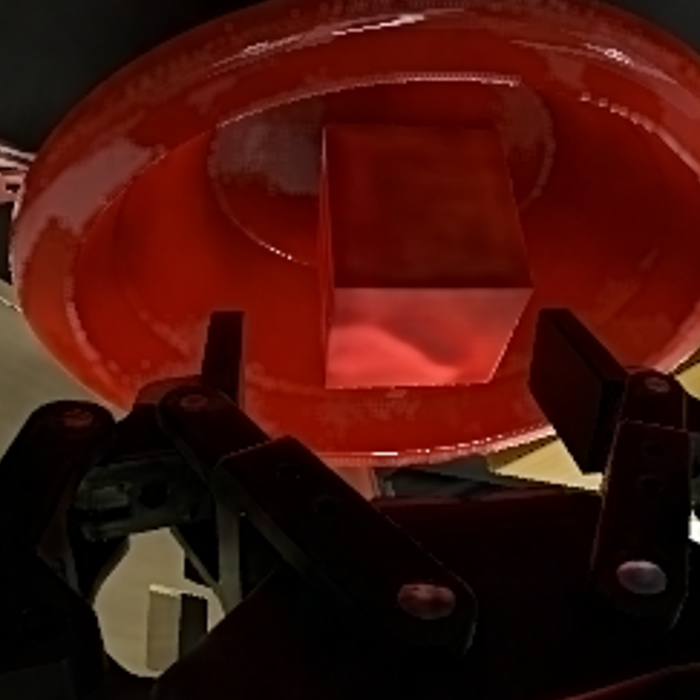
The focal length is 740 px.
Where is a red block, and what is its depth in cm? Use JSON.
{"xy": [410, 220], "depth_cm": 16.8}
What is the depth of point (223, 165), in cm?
19.8
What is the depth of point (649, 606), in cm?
6.7
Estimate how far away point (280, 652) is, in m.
0.071
